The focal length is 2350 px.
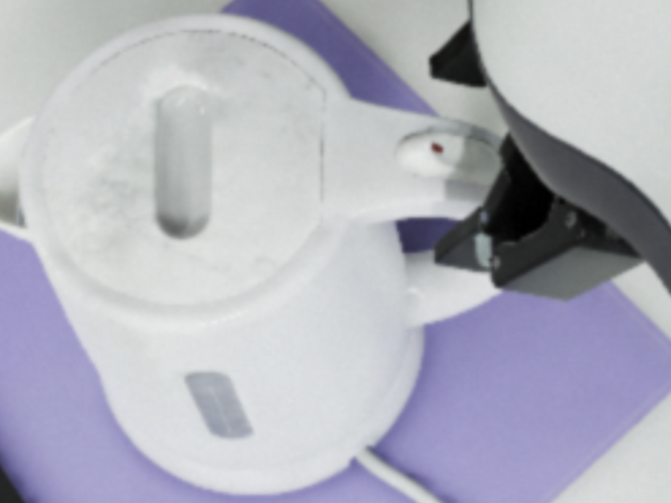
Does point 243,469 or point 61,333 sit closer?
point 243,469

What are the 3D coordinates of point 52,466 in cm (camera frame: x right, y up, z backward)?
(-11.6, -8.8, -96.8)

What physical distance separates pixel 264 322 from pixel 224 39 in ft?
0.345

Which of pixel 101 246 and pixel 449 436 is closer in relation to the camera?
pixel 101 246

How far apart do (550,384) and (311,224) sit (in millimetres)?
193

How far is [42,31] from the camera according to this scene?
41.25 inches

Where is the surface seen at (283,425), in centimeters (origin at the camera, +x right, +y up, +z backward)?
(-1.9, -6.5, -88.6)

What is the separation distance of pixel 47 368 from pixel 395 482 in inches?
6.16

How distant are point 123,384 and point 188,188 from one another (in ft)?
0.300

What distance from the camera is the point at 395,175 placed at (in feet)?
2.646

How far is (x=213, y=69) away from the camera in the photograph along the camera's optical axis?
2.706ft

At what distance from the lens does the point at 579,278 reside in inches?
28.07

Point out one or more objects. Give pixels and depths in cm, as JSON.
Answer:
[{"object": "white electric kettle", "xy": [286, 267], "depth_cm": 79.7}]

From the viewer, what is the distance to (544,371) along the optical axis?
3.144 ft

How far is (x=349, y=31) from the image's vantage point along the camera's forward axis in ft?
3.371

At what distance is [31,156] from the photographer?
0.824m

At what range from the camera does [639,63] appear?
1.487 feet
